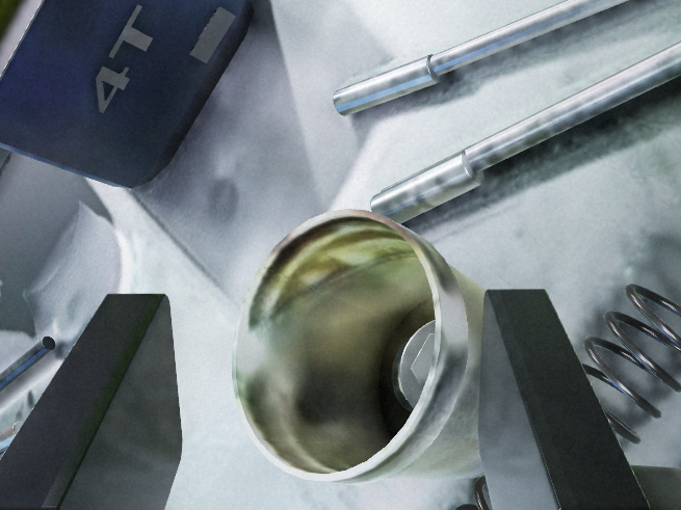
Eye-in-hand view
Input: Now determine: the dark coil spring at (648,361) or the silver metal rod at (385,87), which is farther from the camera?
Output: The silver metal rod
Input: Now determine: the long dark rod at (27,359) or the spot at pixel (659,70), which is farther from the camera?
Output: The long dark rod at (27,359)
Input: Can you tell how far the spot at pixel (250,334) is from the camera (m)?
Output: Approx. 0.325 meters
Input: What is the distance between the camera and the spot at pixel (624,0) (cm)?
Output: Approx. 33.8 centimeters
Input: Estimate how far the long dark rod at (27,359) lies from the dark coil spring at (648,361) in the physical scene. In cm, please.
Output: Approx. 40.6 centimeters
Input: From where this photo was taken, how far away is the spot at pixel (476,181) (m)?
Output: Approx. 0.357 meters
